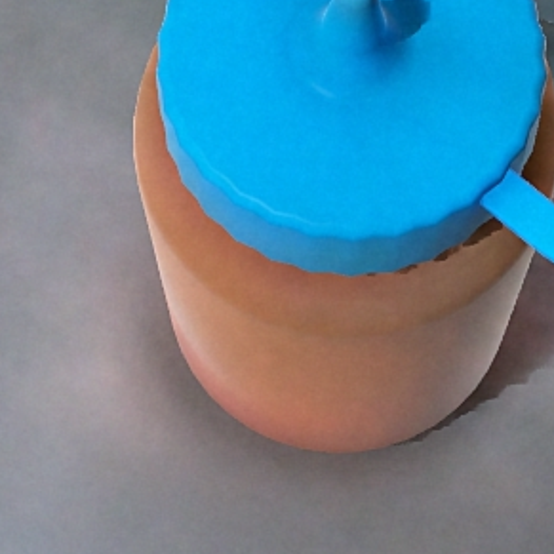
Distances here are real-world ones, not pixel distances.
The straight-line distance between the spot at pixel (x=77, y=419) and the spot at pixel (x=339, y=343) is 4.1 inches.
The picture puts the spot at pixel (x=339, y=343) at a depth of 11.9 inches.
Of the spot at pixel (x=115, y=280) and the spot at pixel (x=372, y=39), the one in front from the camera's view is the spot at pixel (x=372, y=39).
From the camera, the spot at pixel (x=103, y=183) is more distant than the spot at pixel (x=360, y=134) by 5.2 inches.
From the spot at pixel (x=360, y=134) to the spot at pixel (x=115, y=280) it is 5.3 inches.
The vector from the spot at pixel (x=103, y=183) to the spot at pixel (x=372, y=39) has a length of 5.8 inches.
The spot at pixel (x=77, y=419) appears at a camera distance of 15.3 inches.
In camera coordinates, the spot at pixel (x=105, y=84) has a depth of 16.2 inches.
